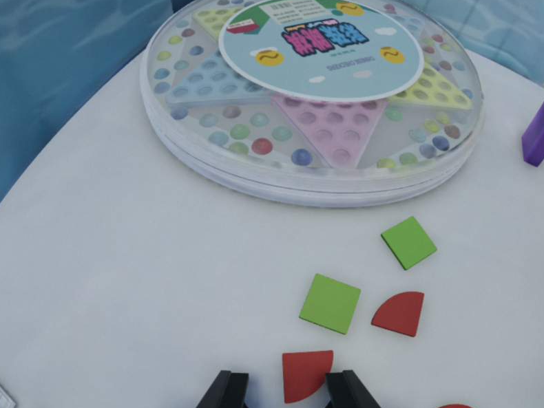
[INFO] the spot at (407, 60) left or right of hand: Right
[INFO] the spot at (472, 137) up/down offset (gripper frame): Up: 13.3 cm
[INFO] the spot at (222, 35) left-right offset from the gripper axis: Left: 5.1 cm
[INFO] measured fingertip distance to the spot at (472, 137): 19.5 cm
